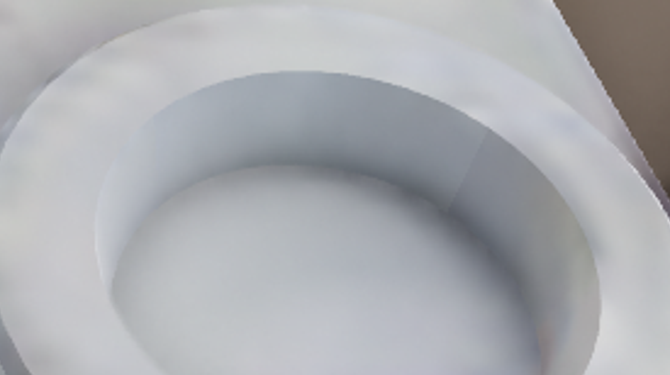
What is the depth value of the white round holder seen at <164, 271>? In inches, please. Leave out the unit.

11.4

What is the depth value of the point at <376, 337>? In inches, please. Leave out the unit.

11.4

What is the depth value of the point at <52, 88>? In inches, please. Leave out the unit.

11.2

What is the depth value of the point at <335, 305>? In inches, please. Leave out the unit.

11.5

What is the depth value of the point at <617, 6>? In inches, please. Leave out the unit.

14.9

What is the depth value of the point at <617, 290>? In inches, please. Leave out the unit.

11.1

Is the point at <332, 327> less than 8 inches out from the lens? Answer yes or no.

no

